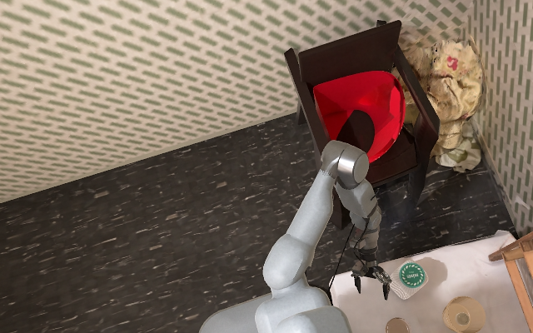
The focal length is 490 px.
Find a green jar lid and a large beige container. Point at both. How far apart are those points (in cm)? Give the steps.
Green jar lid: pixel (416, 275), depth ≈ 171.0 cm
Large beige container: pixel (455, 303), depth ≈ 184.8 cm
Offset in the image plane ≈ 23.4 cm
Depth offset = 184.8 - 171.0 = 13.8 cm
Distance = sqrt(offset in the image plane^2 + depth offset^2) = sqrt(23.4^2 + 13.8^2) = 27.2 cm
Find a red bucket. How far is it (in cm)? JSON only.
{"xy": [376, 96], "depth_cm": 212.2}
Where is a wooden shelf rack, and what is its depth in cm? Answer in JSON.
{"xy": [524, 299], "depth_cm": 169.4}
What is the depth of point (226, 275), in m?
2.459
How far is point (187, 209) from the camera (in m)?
2.607
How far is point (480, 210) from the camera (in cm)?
241.4
